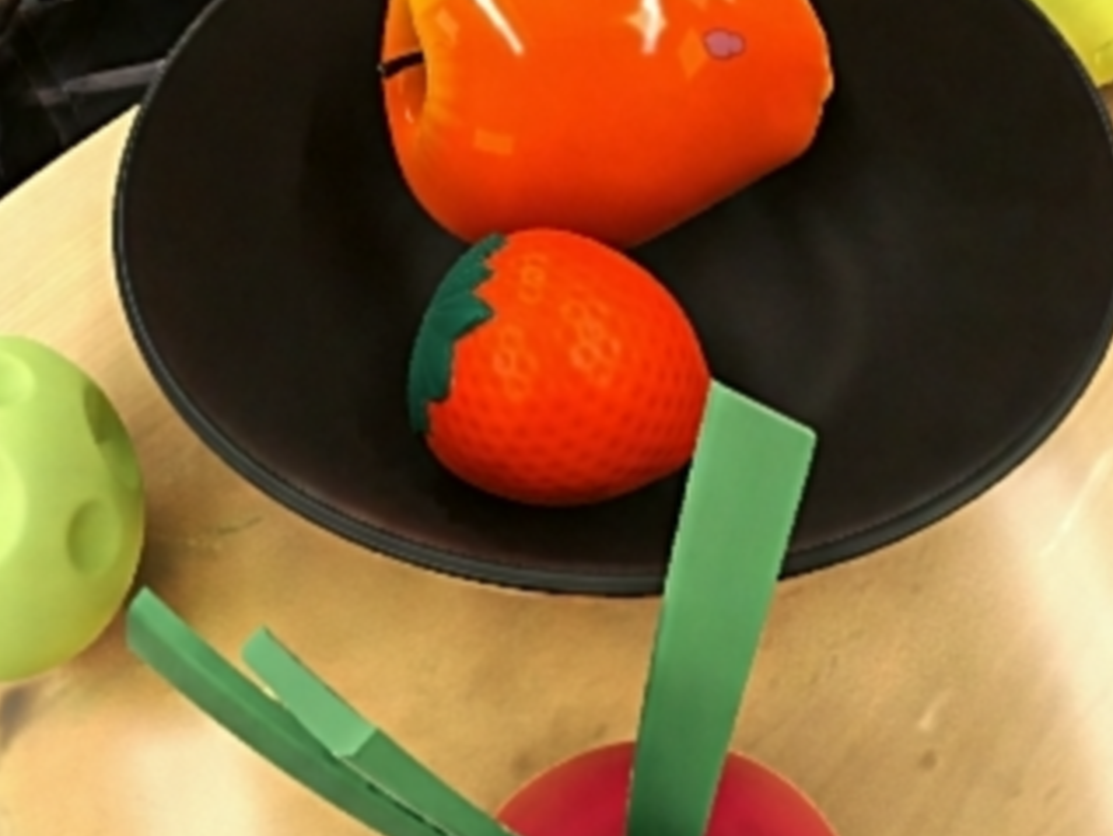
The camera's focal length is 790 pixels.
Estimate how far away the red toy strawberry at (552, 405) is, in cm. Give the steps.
Real size: about 4.2 cm
Opposite edges: (528, 503), (593, 241)
Apparent size = sqrt((593 - 528)^2 + (503 - 241)^2) = 270 px
Distance from the camera = focal length * real size / apparent size = 790 * 4.2 / 270 = 12.3 cm
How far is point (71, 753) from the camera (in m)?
0.123
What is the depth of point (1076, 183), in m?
0.120
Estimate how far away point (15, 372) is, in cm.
10.4
